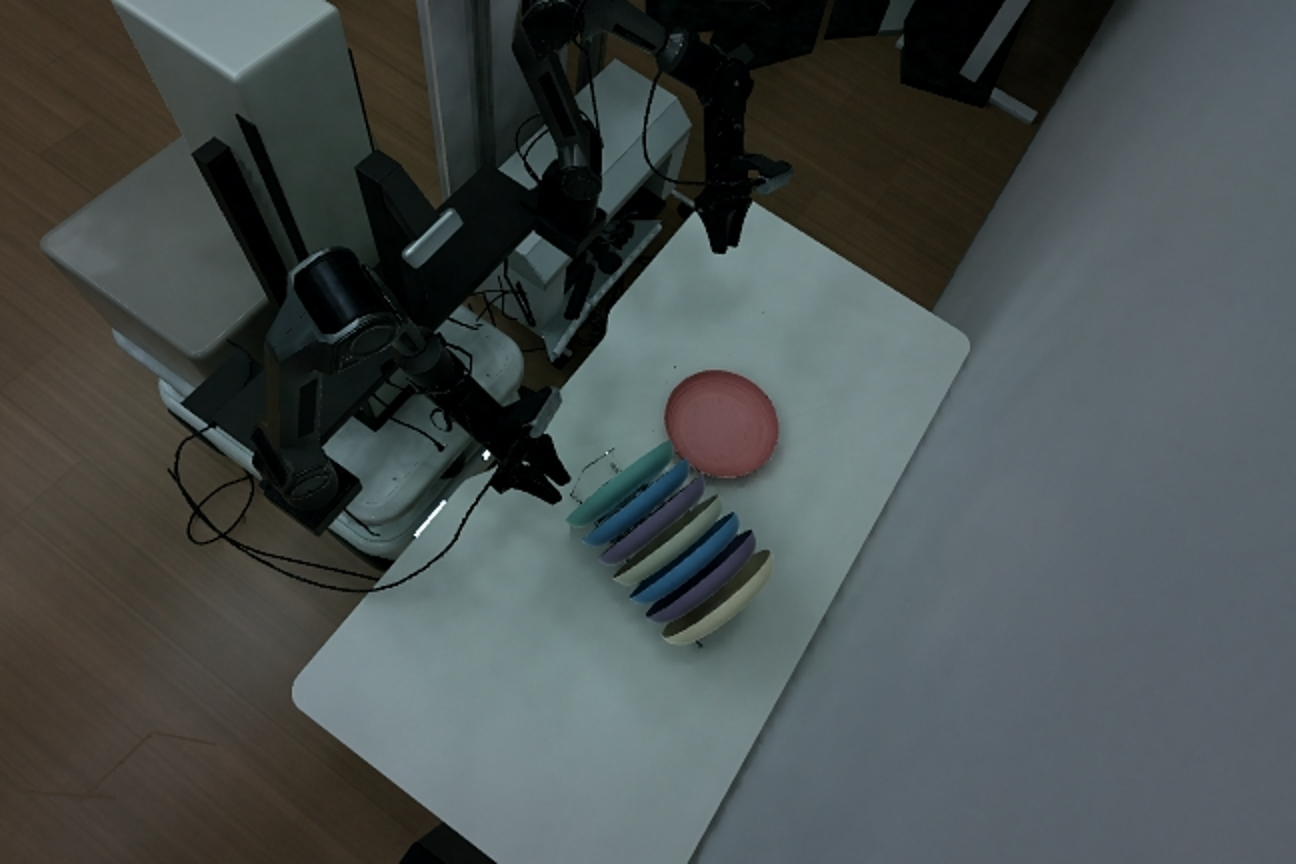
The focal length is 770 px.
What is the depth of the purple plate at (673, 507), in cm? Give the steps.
Physical size ≈ 18.3 cm
Edge pixels: (605, 563), (705, 483)
Size in pixels = sqrt((705 - 605)^2 + (563 - 483)^2) = 128 px
Distance = focal length * physical size / size in pixels = 770 * 18.3 / 128 = 110.1 cm
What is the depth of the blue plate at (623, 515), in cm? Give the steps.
Physical size ≈ 18.3 cm
Edge pixels: (590, 545), (689, 466)
Size in pixels = sqrt((689 - 590)^2 + (545 - 466)^2) = 127 px
Distance = focal length * physical size / size in pixels = 770 * 18.3 / 127 = 111.0 cm
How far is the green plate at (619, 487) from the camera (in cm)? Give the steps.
Physical size ≈ 18.8 cm
Edge pixels: (570, 525), (673, 448)
Size in pixels = sqrt((673 - 570)^2 + (525 - 448)^2) = 129 px
Distance = focal length * physical size / size in pixels = 770 * 18.8 / 129 = 112.2 cm
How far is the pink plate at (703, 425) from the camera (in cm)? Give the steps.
Physical size ≈ 19.8 cm
Edge pixels: (664, 424), (777, 424)
Size in pixels = 777 - 664 = 113 px
Distance = focal length * physical size / size in pixels = 770 * 19.8 / 113 = 134.9 cm
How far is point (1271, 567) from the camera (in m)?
0.42
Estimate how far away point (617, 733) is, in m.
1.11
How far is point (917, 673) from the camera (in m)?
0.77
